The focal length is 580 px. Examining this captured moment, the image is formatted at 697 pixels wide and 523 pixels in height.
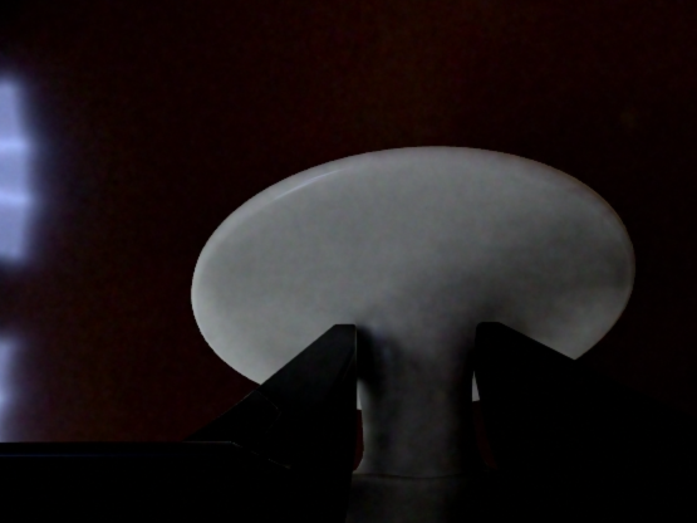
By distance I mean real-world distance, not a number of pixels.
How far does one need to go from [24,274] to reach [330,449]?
0.522 ft

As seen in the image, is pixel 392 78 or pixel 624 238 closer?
pixel 624 238

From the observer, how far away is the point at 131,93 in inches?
7.43

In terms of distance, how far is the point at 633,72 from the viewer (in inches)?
7.41

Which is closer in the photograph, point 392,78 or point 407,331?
point 407,331

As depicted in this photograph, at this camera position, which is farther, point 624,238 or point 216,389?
point 216,389

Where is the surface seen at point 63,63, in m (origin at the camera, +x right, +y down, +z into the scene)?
(-0.092, -0.064, 0.188)

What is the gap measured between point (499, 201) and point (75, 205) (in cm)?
15.0

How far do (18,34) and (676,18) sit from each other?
0.210 m

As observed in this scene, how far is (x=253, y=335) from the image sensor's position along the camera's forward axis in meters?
0.122

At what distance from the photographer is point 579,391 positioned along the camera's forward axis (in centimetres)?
7.4

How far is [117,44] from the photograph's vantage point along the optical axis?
188mm

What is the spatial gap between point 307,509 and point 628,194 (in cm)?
16.8

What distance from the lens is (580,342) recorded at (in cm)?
12.8

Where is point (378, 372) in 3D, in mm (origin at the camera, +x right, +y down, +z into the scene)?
(6, 21, 107)

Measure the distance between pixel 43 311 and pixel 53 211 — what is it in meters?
0.033

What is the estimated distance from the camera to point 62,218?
0.625 feet

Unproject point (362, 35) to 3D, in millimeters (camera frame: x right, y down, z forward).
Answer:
(4, -72, 188)

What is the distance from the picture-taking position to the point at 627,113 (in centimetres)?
18.9

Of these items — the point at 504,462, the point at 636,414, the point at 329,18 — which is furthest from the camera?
the point at 329,18

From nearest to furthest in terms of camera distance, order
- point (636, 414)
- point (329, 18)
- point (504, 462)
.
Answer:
point (636, 414)
point (504, 462)
point (329, 18)

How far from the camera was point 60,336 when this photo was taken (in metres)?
0.193

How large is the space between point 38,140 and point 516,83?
0.156m
